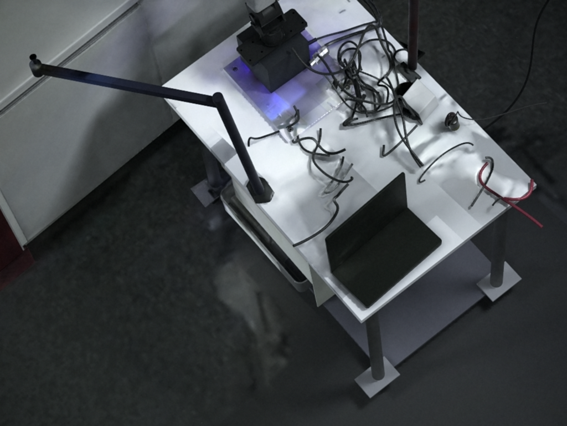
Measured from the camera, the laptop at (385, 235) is 4.4 m away.
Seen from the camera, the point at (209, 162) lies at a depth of 5.1 m.
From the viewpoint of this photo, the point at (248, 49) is 4.5 m away.
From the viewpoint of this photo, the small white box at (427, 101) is 4.5 m away.
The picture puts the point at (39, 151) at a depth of 4.8 m.
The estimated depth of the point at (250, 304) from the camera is 5.1 m.
